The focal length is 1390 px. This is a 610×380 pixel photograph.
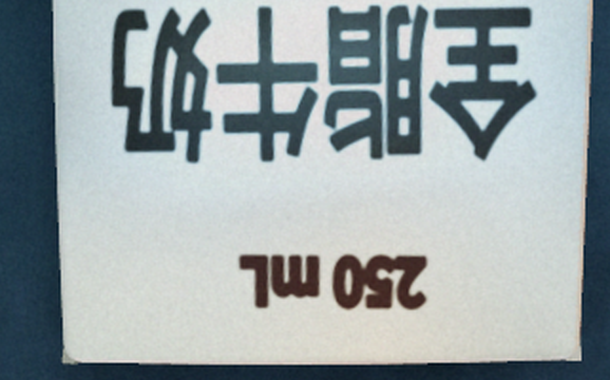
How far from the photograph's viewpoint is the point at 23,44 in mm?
208

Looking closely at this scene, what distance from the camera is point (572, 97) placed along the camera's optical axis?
0.165 metres

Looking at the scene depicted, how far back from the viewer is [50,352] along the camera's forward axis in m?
0.212

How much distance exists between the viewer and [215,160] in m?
0.166

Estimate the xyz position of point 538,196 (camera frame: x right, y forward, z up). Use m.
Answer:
(0.028, 0.166, -0.001)

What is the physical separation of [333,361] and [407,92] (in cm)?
3.4

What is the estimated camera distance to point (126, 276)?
0.168m

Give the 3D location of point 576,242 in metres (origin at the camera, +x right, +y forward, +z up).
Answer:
(0.033, 0.167, -0.006)

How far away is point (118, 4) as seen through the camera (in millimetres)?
165

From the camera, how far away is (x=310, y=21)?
0.538 feet

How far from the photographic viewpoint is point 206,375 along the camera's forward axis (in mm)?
211

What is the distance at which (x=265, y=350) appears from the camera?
0.169 m

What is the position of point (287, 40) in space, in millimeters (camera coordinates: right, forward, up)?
(-2, 164, 18)

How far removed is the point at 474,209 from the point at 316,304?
0.073ft

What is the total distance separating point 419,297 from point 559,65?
0.032 m
